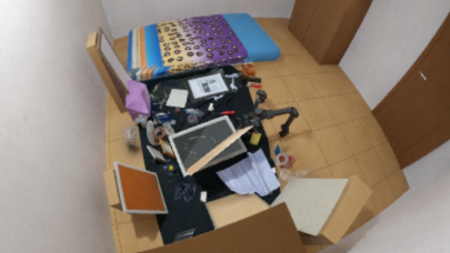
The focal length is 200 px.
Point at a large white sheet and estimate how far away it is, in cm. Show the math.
Pixel: (249, 180)
Opposite edges: (239, 162), (259, 194)
Size in the image = √((259 − 239)² + (194 − 162)²) = 38 px
True size ≈ 34.2 cm
Depth = focal length × true size ÷ size in the image = 200 × 34.2 ÷ 38 = 180.0 cm
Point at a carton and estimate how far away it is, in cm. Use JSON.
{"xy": [353, 185], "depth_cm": 107.3}
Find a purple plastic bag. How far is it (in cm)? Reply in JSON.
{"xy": [142, 108], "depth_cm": 174.1}
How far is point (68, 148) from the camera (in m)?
1.119
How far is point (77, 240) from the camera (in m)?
0.933
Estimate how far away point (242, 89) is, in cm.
219.7
